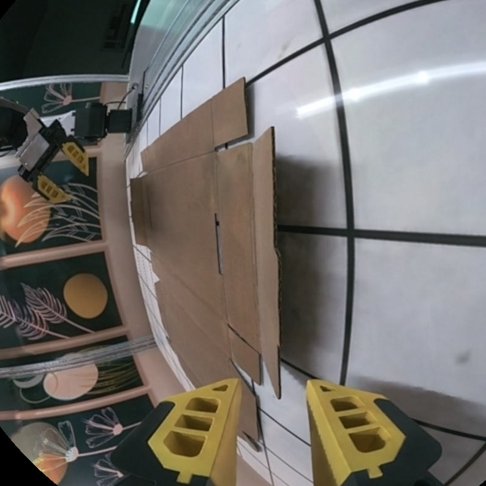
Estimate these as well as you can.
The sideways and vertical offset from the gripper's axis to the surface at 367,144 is 39 mm to the right and 107 mm up.
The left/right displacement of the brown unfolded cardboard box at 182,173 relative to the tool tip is 98 mm to the left.
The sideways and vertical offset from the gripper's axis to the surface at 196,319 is 97 mm to the left and 81 mm down.
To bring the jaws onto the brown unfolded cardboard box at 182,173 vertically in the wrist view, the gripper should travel 103 mm up.
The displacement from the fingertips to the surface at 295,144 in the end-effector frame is 12 mm to the right, 111 mm up and 48 mm forward.
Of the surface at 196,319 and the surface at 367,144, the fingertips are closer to the surface at 367,144.
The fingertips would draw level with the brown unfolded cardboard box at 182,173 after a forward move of 170 mm.
